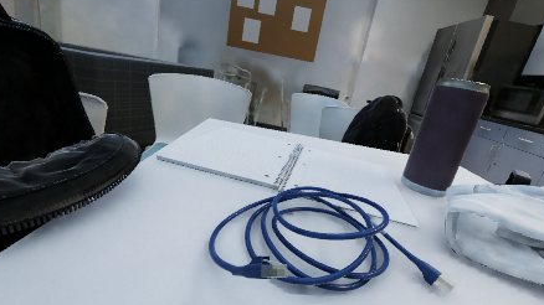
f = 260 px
1. How far from the blue coiled cable @ (263, 267) is the white notebook @ (224, 160)? Tell me briefly.
Looks like 29.6 centimeters.
2. How far into the scene is the spot at pixel (241, 225), counting from the camera? Tell me briefly.
The spot at pixel (241, 225) sits about 29.2 centimeters away.
3. What's the camera's distance to the spot at pixel (358, 137)? Tell me briefly.
103.4 centimeters from the camera.
4. Need depth of the blue coiled cable @ (263, 267) from the camera. Tell me briefly.
17.0 centimeters or so.
5. Work out how far the white notebook @ (224, 160) is from the camera's viewpoint. Tell me briefly.
I'd say 44.9 centimeters.
6. How far back from the lens is the dark bottle @ (430, 175)? Tell me briefly.
I'd say 45.9 centimeters.
